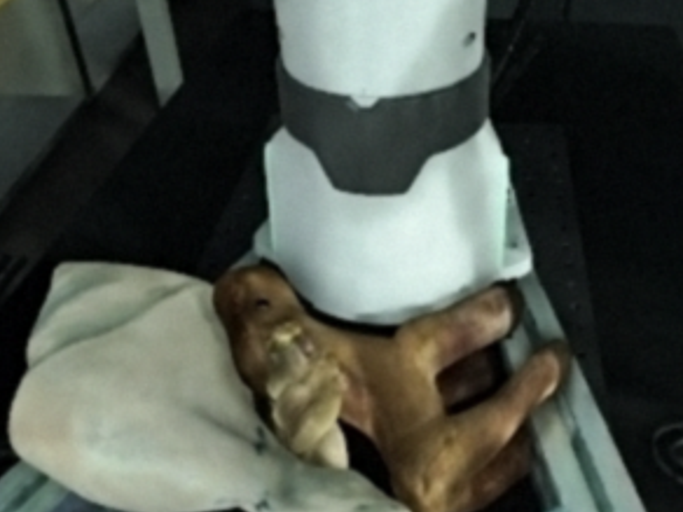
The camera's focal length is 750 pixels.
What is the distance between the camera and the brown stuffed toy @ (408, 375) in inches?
16.1 in
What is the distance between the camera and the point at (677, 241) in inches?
24.3 in
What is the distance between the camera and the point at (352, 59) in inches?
14.7 in
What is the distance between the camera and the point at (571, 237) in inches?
24.0 in
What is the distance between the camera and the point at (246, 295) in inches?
16.6 in
